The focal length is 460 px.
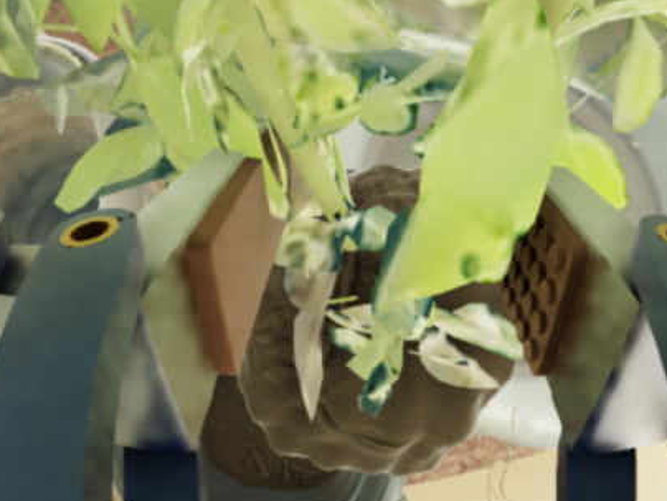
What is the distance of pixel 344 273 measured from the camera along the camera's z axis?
0.123 metres

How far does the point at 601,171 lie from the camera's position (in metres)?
0.061

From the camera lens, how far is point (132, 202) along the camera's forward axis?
20.9cm

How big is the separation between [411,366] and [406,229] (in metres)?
0.068

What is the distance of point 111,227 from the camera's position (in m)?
0.039

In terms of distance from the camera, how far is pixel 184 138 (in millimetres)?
75

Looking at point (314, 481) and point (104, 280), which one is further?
point (314, 481)

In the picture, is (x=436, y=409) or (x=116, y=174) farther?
(x=436, y=409)

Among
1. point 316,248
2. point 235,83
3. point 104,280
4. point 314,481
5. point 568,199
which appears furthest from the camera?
point 314,481

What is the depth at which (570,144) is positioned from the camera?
2.40 inches

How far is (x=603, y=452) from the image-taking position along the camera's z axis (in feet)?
0.144

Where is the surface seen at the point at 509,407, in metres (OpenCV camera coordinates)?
(0.102, 0.093, 0.243)

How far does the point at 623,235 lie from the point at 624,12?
2.7 cm

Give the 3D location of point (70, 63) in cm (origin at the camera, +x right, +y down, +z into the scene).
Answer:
(-15.8, -10.9, 22.3)

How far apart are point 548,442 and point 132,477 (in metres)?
0.247

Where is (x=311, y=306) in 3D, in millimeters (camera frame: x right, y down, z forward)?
(-5, 13, 102)

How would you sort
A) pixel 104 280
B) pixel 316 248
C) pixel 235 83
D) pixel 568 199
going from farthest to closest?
pixel 316 248 > pixel 235 83 > pixel 568 199 > pixel 104 280

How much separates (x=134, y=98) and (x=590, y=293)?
8.1cm

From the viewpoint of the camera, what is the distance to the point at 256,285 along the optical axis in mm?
68

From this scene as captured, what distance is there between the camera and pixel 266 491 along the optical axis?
363 millimetres

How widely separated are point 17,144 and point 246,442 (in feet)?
1.059

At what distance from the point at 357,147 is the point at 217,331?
33.5cm

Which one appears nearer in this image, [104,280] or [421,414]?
[104,280]
